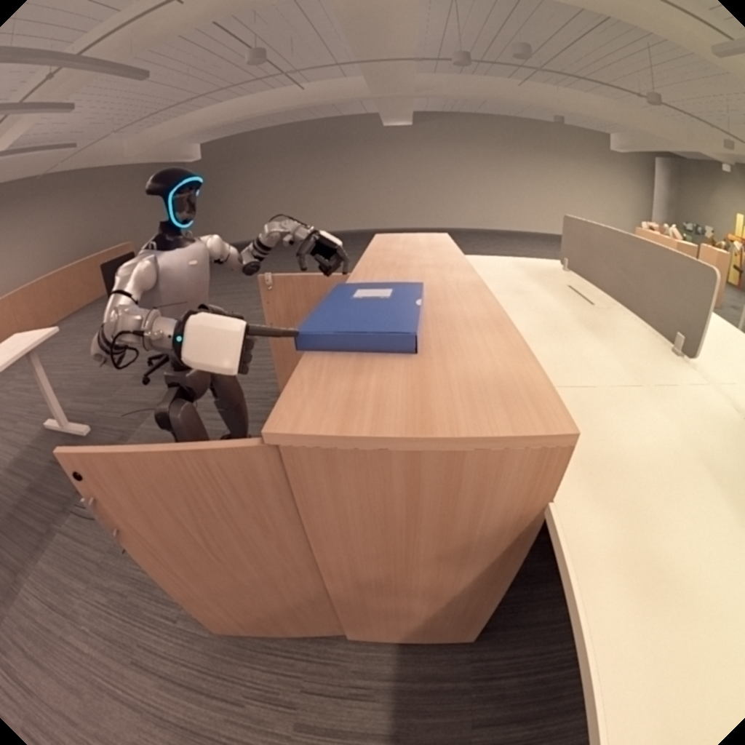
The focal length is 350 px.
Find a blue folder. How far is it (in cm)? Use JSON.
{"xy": [341, 329], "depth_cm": 60.9}
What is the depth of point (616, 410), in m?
0.630
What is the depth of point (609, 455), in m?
0.523
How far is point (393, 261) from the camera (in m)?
1.254
